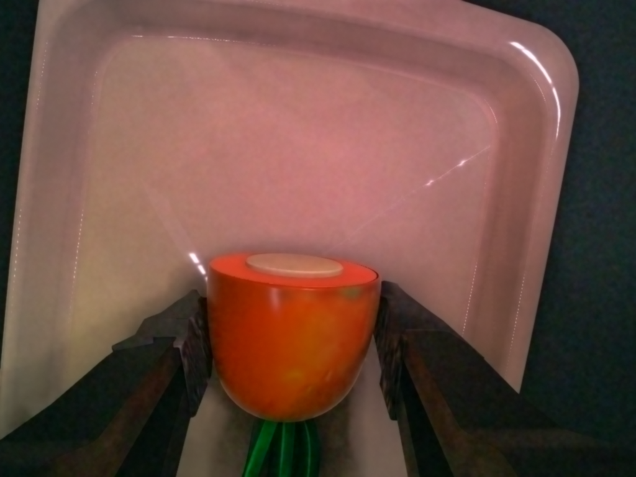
[request] Distance of pixel <371, 138> from the lens? (Unit: millimeters)
[reply] 134 mm
[request] How far is it from pixel <59, 36> over to the orange toy carrot at <305, 321>? (Unit: millimeters)
[reply] 103 mm
[request] I need the actual distance from pixel <585, 87> to pixel <571, 362>, not the on-screen one. (Unit: millimeters)
[reply] 86 mm
[request] Tell me: pixel <59, 36> or the orange toy carrot at <305, 321>, which is nearer the camera?
[reply] The orange toy carrot at <305, 321>
[request] From the viewpoint of this shot, is pixel <585, 87> under 100 mm away? Answer yes or no.
[reply] No
[request] I'd like the distance from the camera to pixel <124, 404>. (Unit: millimeters)
[reply] 76 mm
[request] Work out how far pixel <179, 467> is from the camera's viewpoint. (Unit: millimeters)
[reply] 145 mm
[request] Could you estimate how far pixel <108, 158> is from the camera? (Unit: millimeters)
[reply] 135 mm
